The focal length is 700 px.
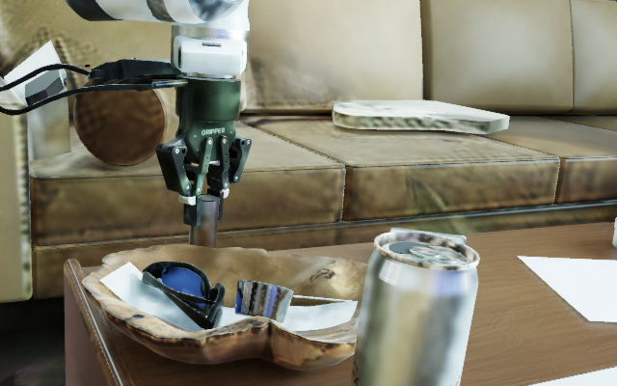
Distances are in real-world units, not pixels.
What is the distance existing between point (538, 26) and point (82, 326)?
6.606 ft

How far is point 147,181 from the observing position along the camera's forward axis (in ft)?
4.13

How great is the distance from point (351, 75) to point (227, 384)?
152.3 centimetres

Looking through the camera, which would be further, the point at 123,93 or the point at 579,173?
the point at 579,173

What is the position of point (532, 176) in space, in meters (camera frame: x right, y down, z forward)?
(0.541, -0.041, 1.696)

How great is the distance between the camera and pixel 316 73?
195.8cm

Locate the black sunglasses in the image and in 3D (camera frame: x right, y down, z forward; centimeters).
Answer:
[175,286], at (-13.4, 9.4, 71.1)

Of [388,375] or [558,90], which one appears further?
[558,90]

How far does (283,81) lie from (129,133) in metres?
0.77

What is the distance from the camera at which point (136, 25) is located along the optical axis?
1.69m

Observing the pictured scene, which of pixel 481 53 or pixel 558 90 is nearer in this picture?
pixel 481 53

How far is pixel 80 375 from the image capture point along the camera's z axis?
2.360ft

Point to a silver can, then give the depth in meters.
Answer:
[442, 284], 0.333 meters

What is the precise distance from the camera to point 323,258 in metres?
0.77

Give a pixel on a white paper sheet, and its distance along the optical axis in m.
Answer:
(598, 289), 0.862 m

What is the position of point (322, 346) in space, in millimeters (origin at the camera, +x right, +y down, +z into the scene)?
(11, 122, 558)

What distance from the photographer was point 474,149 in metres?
1.72

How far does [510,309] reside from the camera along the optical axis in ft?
2.58

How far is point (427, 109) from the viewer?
1.94 meters

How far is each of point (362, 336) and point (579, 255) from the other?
2.417ft
